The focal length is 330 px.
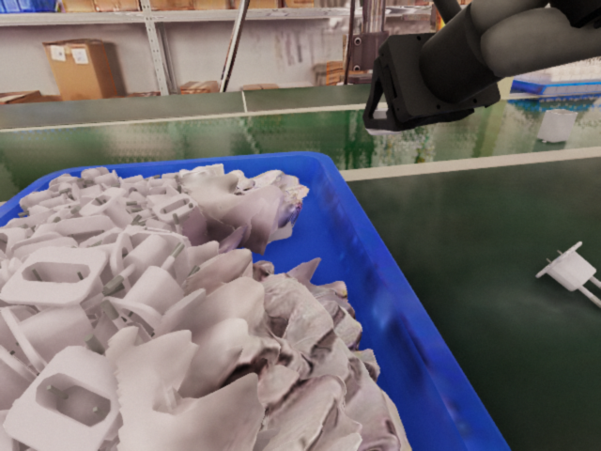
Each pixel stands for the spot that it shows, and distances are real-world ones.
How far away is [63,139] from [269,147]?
0.43 meters

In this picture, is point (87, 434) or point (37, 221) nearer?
point (87, 434)

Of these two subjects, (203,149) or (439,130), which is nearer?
(203,149)

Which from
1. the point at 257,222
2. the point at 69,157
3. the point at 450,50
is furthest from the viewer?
the point at 69,157

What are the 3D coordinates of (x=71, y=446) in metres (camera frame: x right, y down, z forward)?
(-0.075, 0.073, 0.110)

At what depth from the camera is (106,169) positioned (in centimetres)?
40.3

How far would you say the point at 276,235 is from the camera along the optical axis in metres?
0.31

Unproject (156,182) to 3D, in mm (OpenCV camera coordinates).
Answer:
(-156, -46, 363)

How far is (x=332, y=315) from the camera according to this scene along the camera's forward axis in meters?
0.20

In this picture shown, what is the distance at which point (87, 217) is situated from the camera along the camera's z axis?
23.1cm

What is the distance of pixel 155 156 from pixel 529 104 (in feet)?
2.91

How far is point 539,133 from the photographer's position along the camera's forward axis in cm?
59.4

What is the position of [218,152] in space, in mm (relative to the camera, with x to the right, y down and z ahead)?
(-142, -126, 580)

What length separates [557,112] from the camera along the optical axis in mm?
587

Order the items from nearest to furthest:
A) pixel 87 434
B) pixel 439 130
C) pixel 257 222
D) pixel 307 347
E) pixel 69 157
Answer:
pixel 87 434 → pixel 307 347 → pixel 257 222 → pixel 69 157 → pixel 439 130

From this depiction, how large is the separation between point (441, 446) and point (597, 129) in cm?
76.9

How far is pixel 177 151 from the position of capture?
23.24 inches

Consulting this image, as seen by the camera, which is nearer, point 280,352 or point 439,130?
point 280,352

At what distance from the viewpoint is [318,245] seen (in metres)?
0.31

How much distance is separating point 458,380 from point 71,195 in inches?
14.64

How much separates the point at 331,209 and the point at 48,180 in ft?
1.06

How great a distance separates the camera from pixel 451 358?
166mm

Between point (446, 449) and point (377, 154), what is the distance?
1.530 feet
